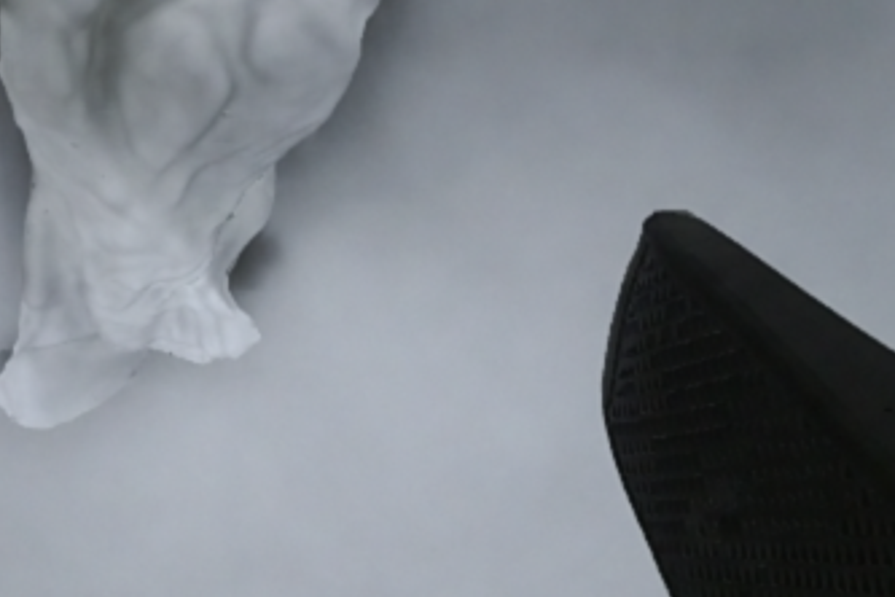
The TCP must translate sideways to align with the larger white crumpled paper seen at [143, 4], by 4 mm left.
Looking down the gripper's axis, the fingertips are behind the larger white crumpled paper seen at [143, 4] by 37 mm.
The approach depth from the fingertips to pixel [598, 256] is about 52 mm.
From the hand camera's perspective, the larger white crumpled paper seen at [143, 4] is offset from the gripper centerline by 16 mm up.
Relative to my fingers, pixel [598, 256] is on my right.
The left/right gap between the gripper fingers and pixel [288, 412] measures 13 mm right.
